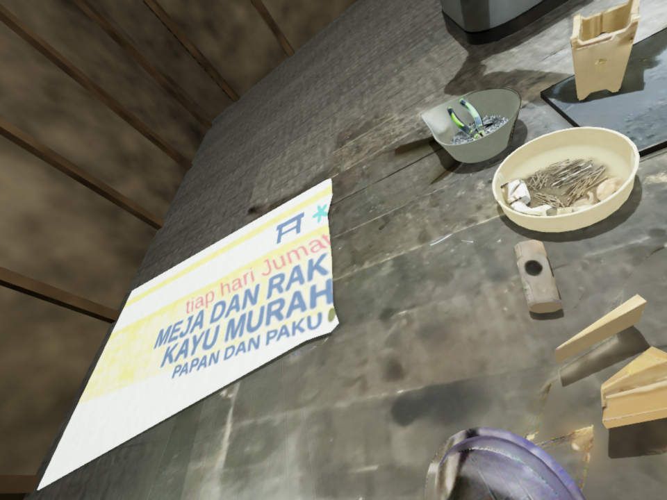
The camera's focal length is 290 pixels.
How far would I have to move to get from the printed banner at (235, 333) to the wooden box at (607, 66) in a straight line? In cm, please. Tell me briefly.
About 126.4 centimeters apart.

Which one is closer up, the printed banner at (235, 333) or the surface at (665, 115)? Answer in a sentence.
The nearer one is the surface at (665, 115).

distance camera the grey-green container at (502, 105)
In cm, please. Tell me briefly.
Approximately 85.0 centimeters.

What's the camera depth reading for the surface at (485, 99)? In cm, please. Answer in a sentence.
The camera is 87.4 centimeters from the surface at (485, 99).

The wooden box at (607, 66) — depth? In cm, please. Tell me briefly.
Roughly 66.8 centimeters.

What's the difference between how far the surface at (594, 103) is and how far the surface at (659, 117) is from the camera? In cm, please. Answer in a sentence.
My estimate is 10.2 centimeters.

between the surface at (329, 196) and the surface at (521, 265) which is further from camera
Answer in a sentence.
The surface at (329, 196) is deeper.

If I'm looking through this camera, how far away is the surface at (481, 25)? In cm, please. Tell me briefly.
103.3 centimeters, roughly.

